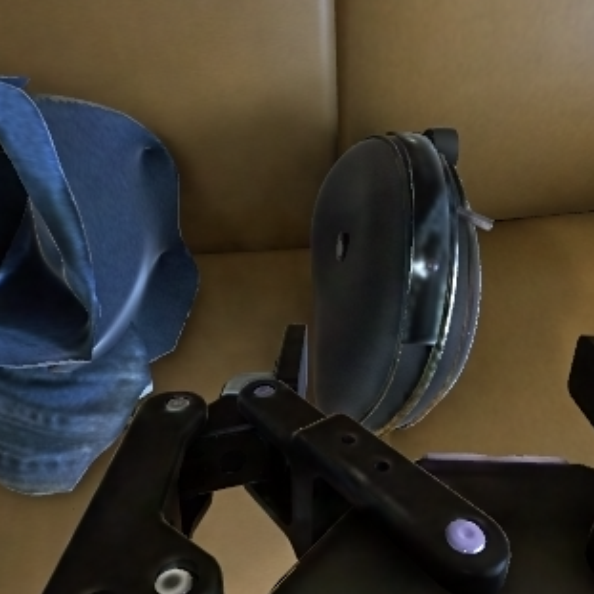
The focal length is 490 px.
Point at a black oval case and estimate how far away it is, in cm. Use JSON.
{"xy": [377, 306], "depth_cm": 31.7}
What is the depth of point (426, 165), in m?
0.329
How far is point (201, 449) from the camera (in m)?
0.104
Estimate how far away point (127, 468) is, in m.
0.084
